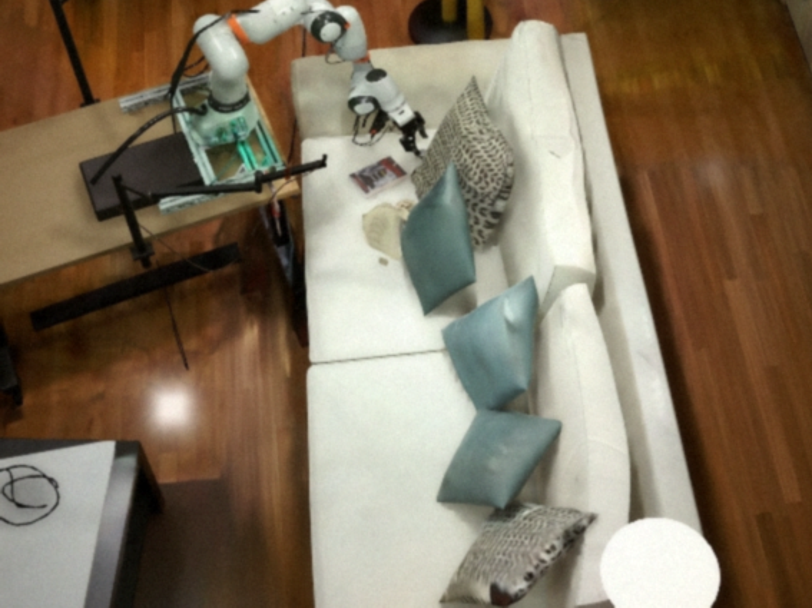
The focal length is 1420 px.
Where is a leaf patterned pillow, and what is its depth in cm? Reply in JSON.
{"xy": [507, 554], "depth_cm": 380.9}
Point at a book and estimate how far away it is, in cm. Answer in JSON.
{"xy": [363, 179], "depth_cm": 484.1}
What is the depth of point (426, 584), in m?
4.022
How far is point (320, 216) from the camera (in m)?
4.785
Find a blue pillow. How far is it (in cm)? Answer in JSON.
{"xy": [519, 438], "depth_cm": 403.6}
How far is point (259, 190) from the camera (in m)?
4.112
